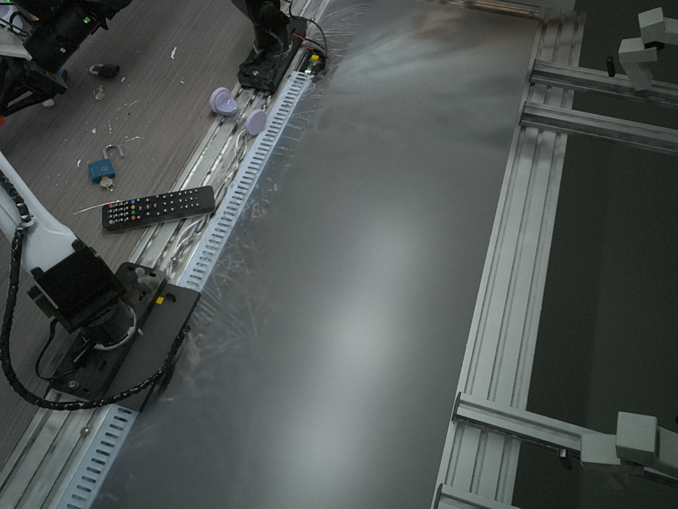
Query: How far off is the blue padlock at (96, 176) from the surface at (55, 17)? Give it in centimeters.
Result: Roughly 24.6 centimeters
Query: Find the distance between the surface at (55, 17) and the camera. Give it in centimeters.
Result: Roughly 83.4 centimeters
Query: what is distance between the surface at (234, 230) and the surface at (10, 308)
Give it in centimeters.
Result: Roughly 35.0 centimeters
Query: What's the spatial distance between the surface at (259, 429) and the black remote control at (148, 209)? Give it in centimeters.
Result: Roughly 39.1 centimeters
